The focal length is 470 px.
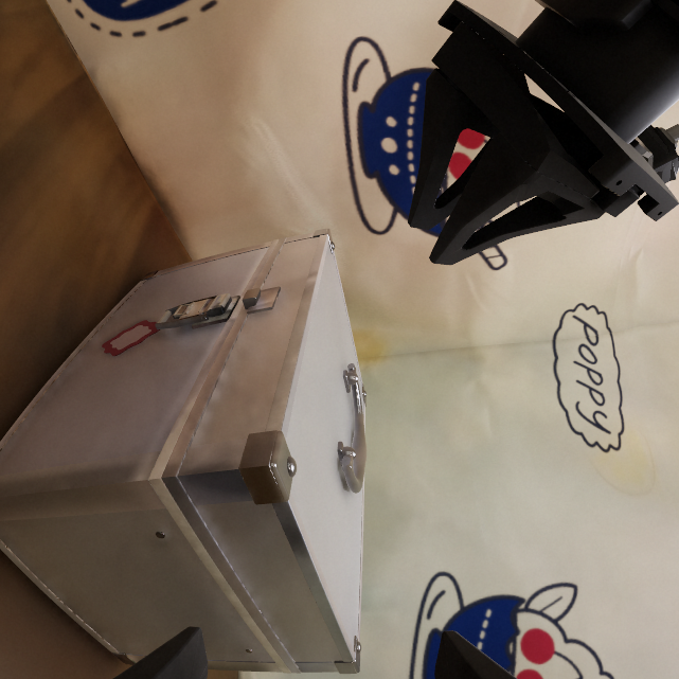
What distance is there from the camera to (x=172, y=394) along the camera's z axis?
0.183 meters

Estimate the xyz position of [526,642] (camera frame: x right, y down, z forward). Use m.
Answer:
(0.175, 0.258, 0.334)

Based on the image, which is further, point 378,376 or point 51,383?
point 378,376

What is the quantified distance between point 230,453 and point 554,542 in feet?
1.316

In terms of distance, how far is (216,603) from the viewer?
17.4cm

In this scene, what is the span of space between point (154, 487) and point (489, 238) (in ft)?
0.558

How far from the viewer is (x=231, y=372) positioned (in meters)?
0.187

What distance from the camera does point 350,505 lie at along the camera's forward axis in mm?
255

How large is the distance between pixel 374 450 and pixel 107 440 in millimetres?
380

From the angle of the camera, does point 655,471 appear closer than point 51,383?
No

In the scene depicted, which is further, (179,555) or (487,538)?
(487,538)

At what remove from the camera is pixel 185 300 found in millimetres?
284

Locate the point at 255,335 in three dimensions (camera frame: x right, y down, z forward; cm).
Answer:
(-3.8, -0.2, 21.3)

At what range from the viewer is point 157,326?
0.243 m

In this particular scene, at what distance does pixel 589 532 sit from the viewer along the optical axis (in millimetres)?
413

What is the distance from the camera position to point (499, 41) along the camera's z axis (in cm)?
14.3

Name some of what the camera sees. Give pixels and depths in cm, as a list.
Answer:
- silver medicine box [254, 433]: 14.4 cm

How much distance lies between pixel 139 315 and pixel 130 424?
13.4cm
